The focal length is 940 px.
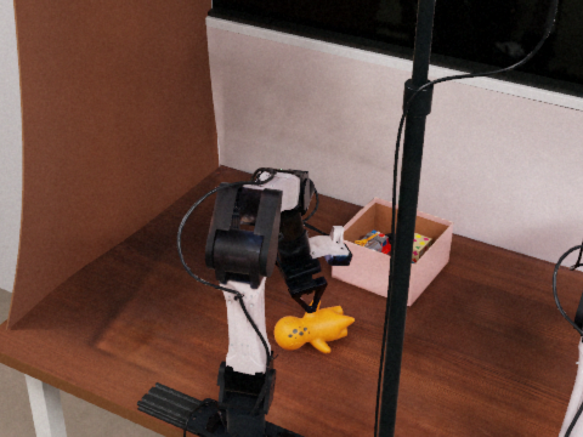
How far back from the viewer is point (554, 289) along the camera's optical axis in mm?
1310

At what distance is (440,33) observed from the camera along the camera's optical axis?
6.364 feet

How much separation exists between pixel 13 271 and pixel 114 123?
1347 mm

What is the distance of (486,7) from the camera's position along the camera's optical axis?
1865 mm

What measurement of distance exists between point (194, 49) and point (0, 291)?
138.1 centimetres

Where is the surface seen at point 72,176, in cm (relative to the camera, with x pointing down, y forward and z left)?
(-7.9, 177.7, 41.6)

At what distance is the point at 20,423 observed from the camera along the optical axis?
2605mm

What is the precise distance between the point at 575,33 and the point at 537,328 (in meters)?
0.572

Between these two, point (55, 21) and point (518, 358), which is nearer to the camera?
point (55, 21)

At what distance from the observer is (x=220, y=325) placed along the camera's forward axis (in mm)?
1817

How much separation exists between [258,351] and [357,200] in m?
0.819

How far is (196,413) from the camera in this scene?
157.9 cm

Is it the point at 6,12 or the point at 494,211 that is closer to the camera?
the point at 494,211

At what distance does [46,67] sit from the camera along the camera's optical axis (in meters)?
1.546

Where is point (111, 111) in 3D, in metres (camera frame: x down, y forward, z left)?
(-0.210, 1.834, 0.353)

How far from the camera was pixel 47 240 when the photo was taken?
1777mm

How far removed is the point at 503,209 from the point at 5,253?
67.17 inches

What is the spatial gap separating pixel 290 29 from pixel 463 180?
0.501 meters

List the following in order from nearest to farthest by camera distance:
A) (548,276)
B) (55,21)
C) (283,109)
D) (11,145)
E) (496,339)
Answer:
(55,21) → (496,339) → (548,276) → (283,109) → (11,145)

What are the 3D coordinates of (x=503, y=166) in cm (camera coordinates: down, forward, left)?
(-10.7, 195.8, -44.1)

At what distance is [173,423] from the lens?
159.3 centimetres

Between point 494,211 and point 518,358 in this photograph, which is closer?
point 518,358

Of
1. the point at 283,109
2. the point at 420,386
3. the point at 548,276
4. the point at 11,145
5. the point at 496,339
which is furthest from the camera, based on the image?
the point at 11,145
